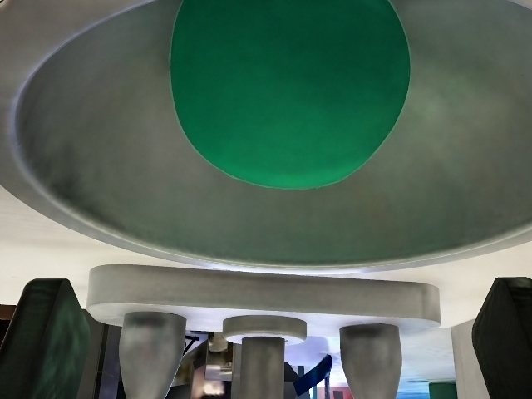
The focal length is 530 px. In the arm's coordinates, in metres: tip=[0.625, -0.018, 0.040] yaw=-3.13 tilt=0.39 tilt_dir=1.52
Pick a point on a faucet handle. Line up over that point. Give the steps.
Faucet handle: at (155, 346)
Where the gripper would land: (279, 133)
Error right in the image ~ -0.047 m
Error up in the image ~ -0.115 m
Image right, in the arm's axes = (cos(yaw), sin(yaw)) = (cos(-3.13), sin(-3.13)) = (-1.000, -0.012)
Image up, in the arm's axes = (-sin(yaw), cos(yaw)) = (0.012, -1.000)
Move = error right * image right + error up * image up = -0.047 * (-1.000, -0.012) + (-0.115) * (0.012, -1.000) = (0.046, 0.116) m
Target = tip + move = (0.625, -0.018) + (0.046, 0.116) = (0.671, 0.098) m
Length of the move = sqrt(0.046**2 + 0.116**2) = 0.125 m
Lined up to begin with (within 0.02 m)? 0.125 >= 0.02, so no
